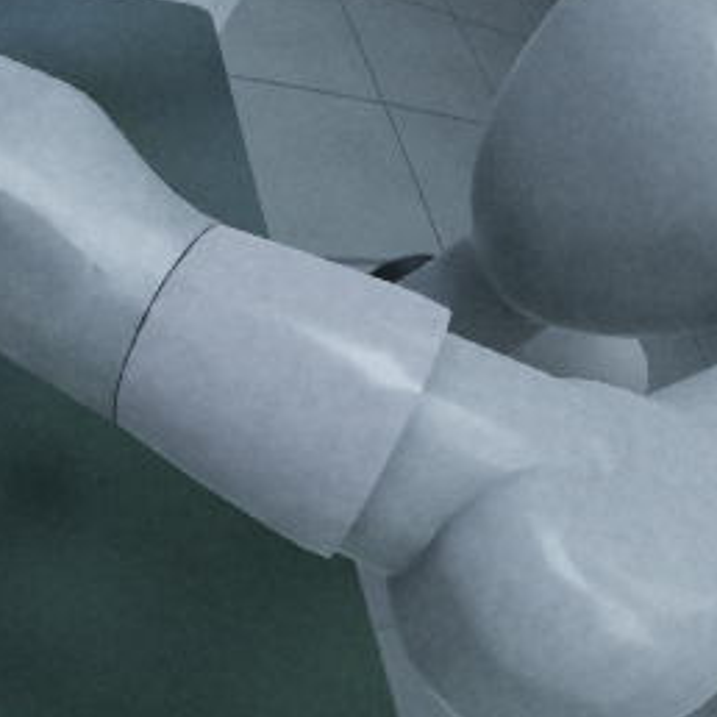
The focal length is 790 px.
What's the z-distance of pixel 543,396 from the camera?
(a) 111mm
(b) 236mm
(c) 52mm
b
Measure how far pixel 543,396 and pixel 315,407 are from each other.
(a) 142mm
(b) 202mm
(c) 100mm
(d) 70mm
d
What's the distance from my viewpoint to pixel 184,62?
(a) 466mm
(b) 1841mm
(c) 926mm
c
